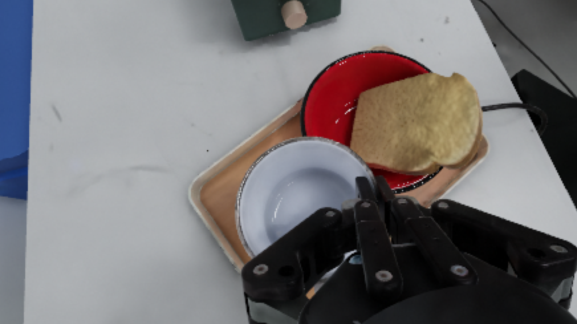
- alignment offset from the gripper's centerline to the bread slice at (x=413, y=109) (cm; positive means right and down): [+6.3, -3.2]
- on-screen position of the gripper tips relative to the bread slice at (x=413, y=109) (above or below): below
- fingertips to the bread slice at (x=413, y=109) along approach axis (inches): 4.8
